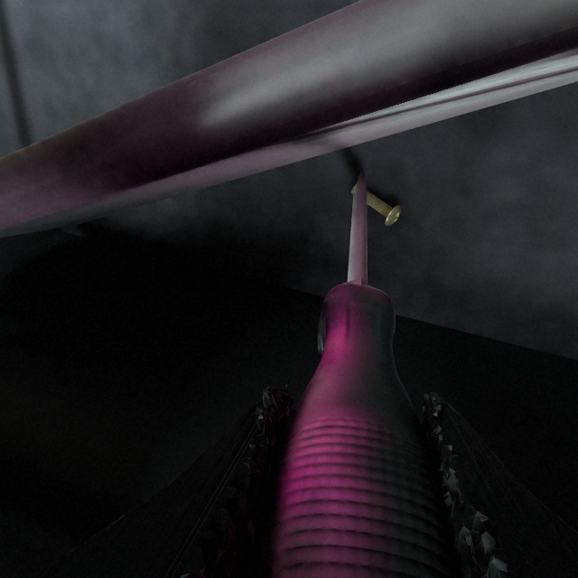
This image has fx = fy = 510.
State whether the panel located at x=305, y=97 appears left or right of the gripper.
left
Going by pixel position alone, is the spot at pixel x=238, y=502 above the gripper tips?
no
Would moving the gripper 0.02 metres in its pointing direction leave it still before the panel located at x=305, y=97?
yes
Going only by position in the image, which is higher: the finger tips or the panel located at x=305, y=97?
the panel located at x=305, y=97
